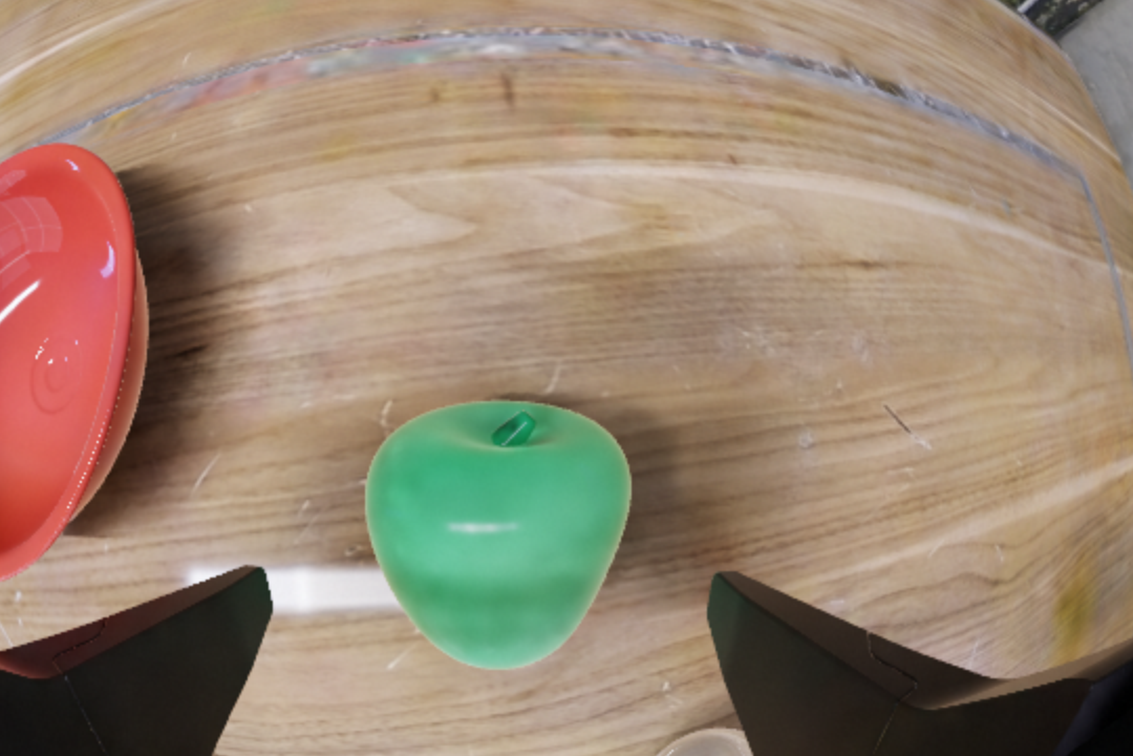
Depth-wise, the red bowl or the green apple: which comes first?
Of the red bowl and the green apple, the shallower in depth is the green apple.

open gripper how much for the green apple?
The green apple measures 0.060 meters across.

